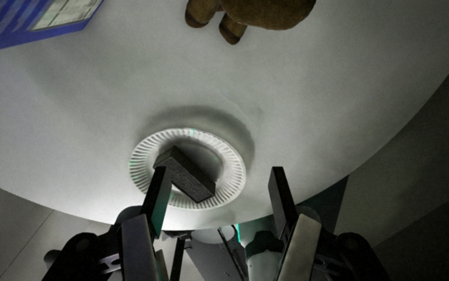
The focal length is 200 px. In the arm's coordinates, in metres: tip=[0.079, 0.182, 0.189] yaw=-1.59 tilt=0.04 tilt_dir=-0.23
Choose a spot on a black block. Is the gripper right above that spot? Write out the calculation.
Black block: at (197, 180)
Where the gripper would land: (221, 78)
Offset right in the picture ≈ -0.045 m
Offset up in the picture ≈ -0.176 m
Picture right, in the arm's axes = (cos(yaw), sin(yaw)) = (cos(-1.59), sin(-1.59)) = (-0.019, -1.000)
Picture up, in the arm's axes = (-sin(yaw), cos(yaw)) = (1.000, -0.019)
Move = offset right × picture right + offset up × picture up = -0.045 × (-0.019, -1.000) + (-0.176) × (1.000, -0.019) = (-0.175, 0.048) m
New position = tip + move = (0.079, 0.182) + (-0.175, 0.048) = (-0.096, 0.230) m
Length of the move = √((-0.175)² + 0.048²) = 0.181 m
Lined up (within 0.02 m)? 0.181 ≥ 0.02, so no
